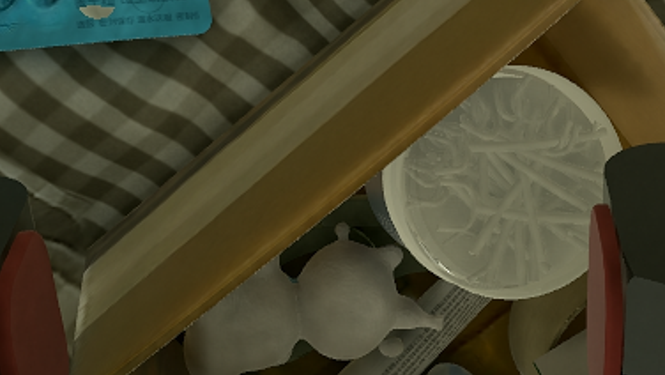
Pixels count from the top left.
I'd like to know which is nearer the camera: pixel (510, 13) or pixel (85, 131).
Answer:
Pixel (510, 13)
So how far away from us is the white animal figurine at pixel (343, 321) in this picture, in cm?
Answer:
Approx. 33.7 centimeters
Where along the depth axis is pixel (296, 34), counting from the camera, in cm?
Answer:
Approx. 37.1 centimeters
